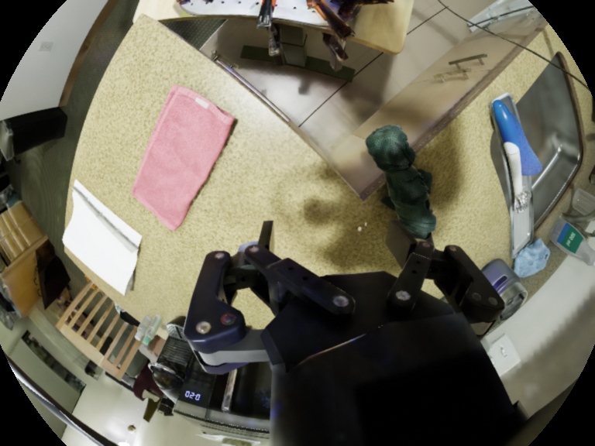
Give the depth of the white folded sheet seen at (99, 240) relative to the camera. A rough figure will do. approx. 45 cm
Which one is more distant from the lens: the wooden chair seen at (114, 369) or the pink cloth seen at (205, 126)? the wooden chair
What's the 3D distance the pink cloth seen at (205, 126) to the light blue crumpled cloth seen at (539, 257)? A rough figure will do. approx. 93 cm
